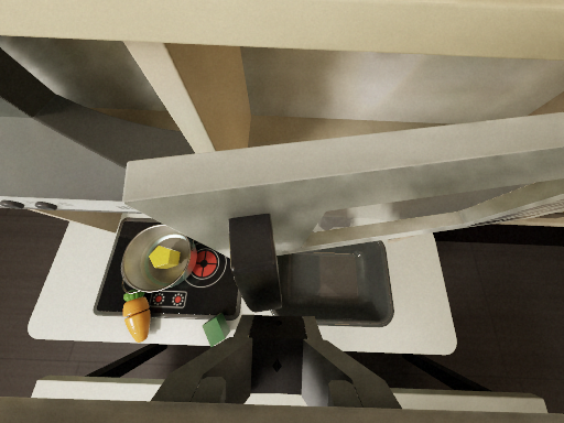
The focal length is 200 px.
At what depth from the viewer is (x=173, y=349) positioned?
2.708ft

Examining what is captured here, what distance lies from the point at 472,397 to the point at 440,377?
249mm

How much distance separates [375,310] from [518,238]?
1.172 meters

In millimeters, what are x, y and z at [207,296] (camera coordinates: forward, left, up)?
(385, 144, -166)

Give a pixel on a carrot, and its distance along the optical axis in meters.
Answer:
[139, 321], 0.341 meters

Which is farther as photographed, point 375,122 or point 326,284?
point 326,284

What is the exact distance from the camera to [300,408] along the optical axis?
0.106 feet

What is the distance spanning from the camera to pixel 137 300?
1.154 ft

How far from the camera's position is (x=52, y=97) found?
0.134 m

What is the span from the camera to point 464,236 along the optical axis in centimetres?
100.3

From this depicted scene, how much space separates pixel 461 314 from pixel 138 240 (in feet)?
4.132

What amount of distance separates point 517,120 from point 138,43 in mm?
100

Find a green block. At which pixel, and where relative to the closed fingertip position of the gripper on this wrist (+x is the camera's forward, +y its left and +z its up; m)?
[214, 336], offset (0.250, 0.112, -0.160)

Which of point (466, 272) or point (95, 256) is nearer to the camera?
point (95, 256)

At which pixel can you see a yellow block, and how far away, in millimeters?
(169,260), 366 millimeters

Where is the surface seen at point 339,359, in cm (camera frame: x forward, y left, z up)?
(5.3, -1.6, -4.0)

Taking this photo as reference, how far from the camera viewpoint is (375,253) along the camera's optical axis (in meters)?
0.436

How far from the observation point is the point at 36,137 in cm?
12.9

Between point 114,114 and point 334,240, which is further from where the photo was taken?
point 114,114

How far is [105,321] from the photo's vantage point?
371 millimetres
